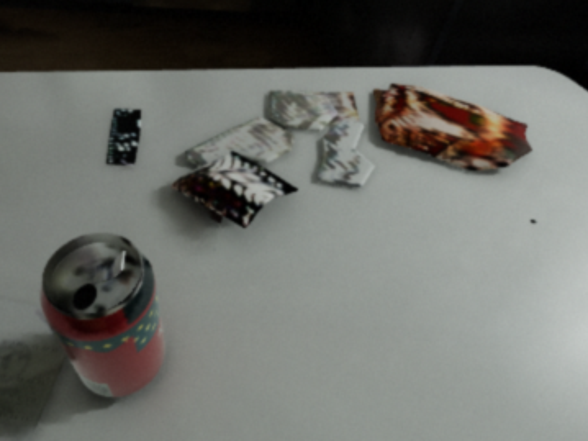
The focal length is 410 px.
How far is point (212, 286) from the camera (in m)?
0.368
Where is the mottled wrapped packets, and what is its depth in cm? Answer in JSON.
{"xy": [330, 110], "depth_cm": 55.4}
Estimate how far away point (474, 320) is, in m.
0.364
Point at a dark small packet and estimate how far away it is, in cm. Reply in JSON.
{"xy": [239, 199], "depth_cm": 39.9}
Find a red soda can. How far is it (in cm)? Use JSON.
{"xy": [76, 297], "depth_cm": 22.2}
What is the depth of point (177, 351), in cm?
32.6
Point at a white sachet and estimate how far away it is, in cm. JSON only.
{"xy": [354, 171], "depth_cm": 47.8}
